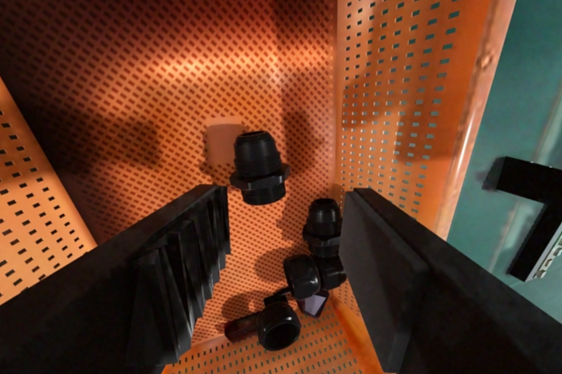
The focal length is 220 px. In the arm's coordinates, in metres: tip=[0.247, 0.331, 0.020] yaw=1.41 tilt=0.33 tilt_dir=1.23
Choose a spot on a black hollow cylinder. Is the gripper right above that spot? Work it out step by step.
Black hollow cylinder: pixel (281, 331)
Where the gripper would land: (254, 176)
Gap right in the picture ≈ 0.021 m
Gap up in the picture ≈ -0.168 m
Picture right, in the arm's axes = (cos(yaw), sin(yaw)) = (cos(1.41), sin(1.41)) = (0.160, 0.987)
Picture up, in the arm's axes = (-sin(yaw), cos(yaw)) = (-0.987, 0.160)
Move = gap right × picture right + gap up × picture up = 0.021 × (0.160, 0.987) + (-0.168) × (-0.987, 0.160) = (0.169, -0.006) m
Goal = tip + move = (0.247, 0.331) + (0.169, -0.006) = (0.416, 0.325) m
Distance to move = √(0.169² + (-0.006)²) = 0.169 m
Lined up (within 0.02 m)? 0.169 ≥ 0.02, so no
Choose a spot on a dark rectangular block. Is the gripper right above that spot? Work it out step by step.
Dark rectangular block: pixel (239, 333)
Where the gripper would land: (254, 176)
Gap right in the picture ≈ -0.018 m
Gap up in the picture ≈ -0.168 m
Picture right, in the arm's axes = (cos(yaw), sin(yaw)) = (cos(1.41), sin(1.41)) = (0.160, 0.987)
Picture up, in the arm's axes = (-sin(yaw), cos(yaw)) = (-0.987, 0.160)
Move = gap right × picture right + gap up × picture up = -0.018 × (0.160, 0.987) + (-0.168) × (-0.987, 0.160) = (0.163, -0.045) m
Goal = tip + move = (0.247, 0.331) + (0.163, -0.045) = (0.410, 0.286) m
Distance to move = √(0.163² + (-0.045)²) = 0.169 m
Lined up (within 0.02 m)? 0.169 ≥ 0.02, so no
